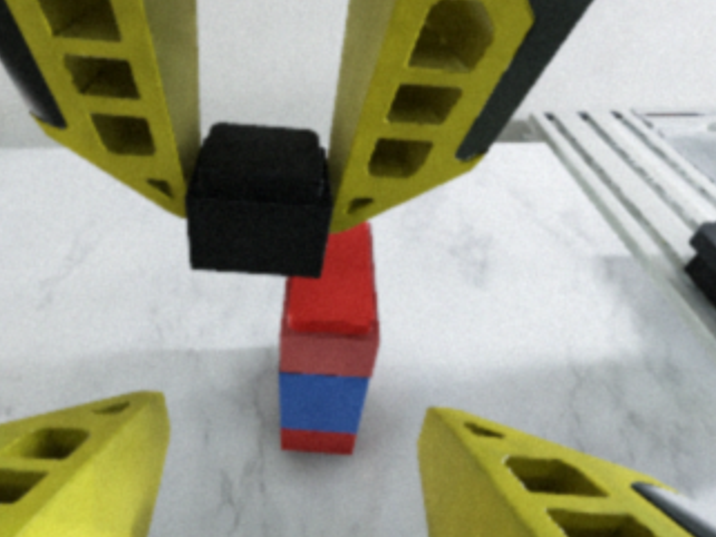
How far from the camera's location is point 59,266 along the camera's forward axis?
10.13 inches

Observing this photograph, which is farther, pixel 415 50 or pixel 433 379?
pixel 433 379

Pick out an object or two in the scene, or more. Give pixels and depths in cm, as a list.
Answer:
- blue toy brick (311,404): 16.0 cm
- black small toy brick (246,226): 9.7 cm

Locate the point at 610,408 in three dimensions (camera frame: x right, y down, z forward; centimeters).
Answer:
(11.1, 7.0, 22.7)

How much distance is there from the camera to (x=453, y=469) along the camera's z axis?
76 mm

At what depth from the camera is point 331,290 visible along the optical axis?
0.147 m

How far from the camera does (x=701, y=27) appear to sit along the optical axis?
0.478m

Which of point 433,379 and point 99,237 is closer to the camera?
point 433,379

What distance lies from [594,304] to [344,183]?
0.231 m

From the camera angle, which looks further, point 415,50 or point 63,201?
point 63,201

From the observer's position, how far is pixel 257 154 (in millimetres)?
100

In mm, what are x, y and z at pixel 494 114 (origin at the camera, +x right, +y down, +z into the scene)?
(20, -24, 87)

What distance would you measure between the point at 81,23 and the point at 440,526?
0.107 m

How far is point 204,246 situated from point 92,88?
36 mm

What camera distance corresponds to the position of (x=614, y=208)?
368mm

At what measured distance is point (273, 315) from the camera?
24.7 centimetres

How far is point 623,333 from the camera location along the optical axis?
0.268 meters

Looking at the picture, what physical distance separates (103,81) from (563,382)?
231 millimetres
